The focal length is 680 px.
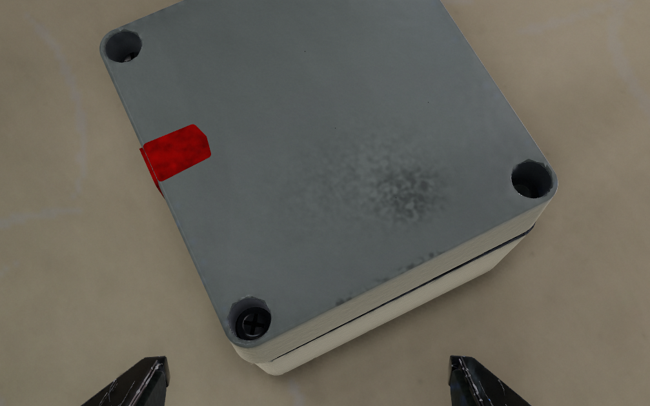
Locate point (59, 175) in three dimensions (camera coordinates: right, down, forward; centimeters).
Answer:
(-8.0, -0.8, 20.5)

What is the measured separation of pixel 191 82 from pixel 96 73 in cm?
8.5

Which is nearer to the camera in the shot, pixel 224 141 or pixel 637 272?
pixel 224 141

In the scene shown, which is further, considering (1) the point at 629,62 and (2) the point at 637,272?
(1) the point at 629,62

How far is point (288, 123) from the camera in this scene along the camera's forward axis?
0.142 m

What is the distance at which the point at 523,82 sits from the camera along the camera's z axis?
8.40 inches

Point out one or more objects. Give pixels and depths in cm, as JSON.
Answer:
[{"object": "grey lid", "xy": [290, 162], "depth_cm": 13.9}]

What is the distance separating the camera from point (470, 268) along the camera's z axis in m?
0.166

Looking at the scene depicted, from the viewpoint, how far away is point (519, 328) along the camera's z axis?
0.615 feet

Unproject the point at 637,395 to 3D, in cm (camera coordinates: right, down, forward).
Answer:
(8.4, 5.1, 18.1)

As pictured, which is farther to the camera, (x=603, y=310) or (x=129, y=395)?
(x=603, y=310)

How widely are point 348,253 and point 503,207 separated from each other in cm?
3.3

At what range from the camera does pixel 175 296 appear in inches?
7.55

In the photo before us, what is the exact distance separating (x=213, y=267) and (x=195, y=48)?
0.164 ft

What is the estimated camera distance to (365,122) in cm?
14.2

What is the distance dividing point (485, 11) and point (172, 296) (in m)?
0.135

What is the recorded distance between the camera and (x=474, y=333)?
18.7cm

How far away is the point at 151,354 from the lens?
0.612 feet
